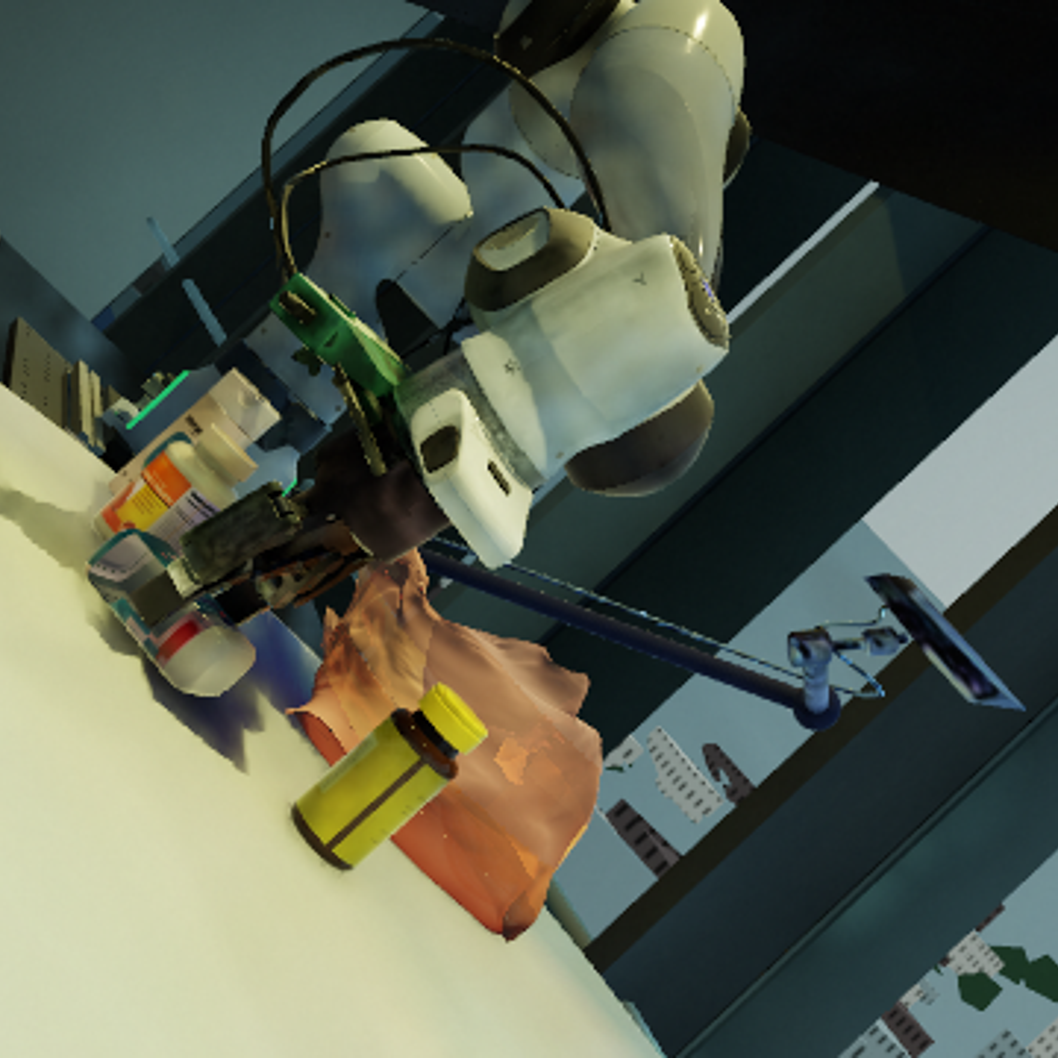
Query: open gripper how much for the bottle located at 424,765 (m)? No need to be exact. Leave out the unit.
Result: 0.05
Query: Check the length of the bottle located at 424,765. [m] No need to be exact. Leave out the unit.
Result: 0.09
